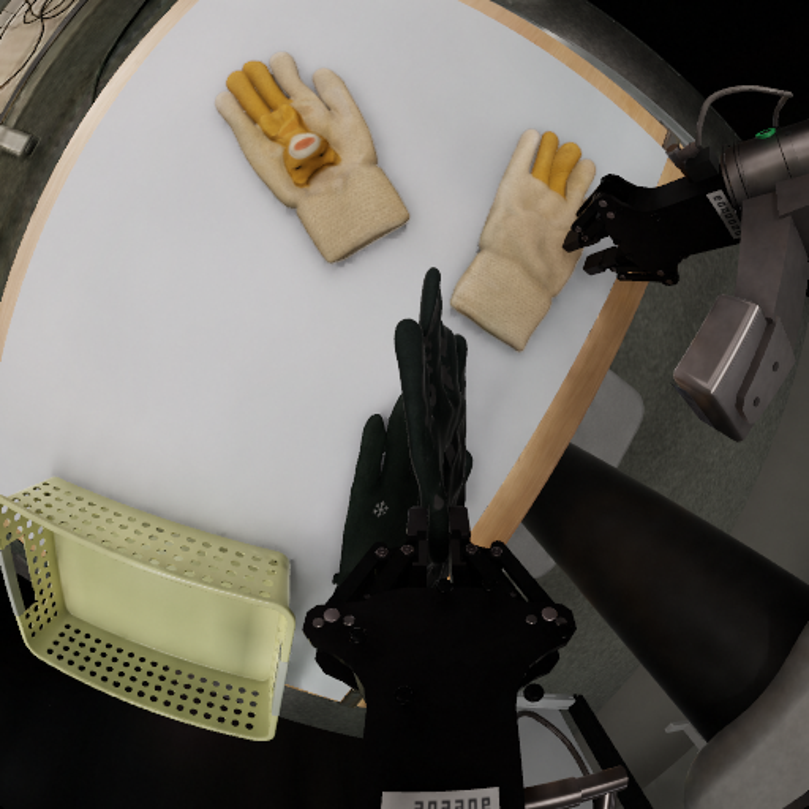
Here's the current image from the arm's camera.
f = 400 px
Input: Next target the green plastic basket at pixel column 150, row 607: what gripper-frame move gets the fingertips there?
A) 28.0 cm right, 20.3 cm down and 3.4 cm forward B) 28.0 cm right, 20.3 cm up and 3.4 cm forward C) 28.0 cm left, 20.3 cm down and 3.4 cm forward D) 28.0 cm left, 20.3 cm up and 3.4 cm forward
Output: C) 28.0 cm left, 20.3 cm down and 3.4 cm forward
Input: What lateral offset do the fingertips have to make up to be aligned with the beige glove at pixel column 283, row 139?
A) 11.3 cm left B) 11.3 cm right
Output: A) 11.3 cm left
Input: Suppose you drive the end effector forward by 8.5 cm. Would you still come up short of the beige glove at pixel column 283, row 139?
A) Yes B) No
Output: A) Yes
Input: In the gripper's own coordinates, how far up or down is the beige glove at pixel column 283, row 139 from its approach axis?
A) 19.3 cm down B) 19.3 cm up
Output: B) 19.3 cm up
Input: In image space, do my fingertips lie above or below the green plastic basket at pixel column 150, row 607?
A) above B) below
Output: A) above
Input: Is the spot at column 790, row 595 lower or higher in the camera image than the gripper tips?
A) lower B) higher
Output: A) lower
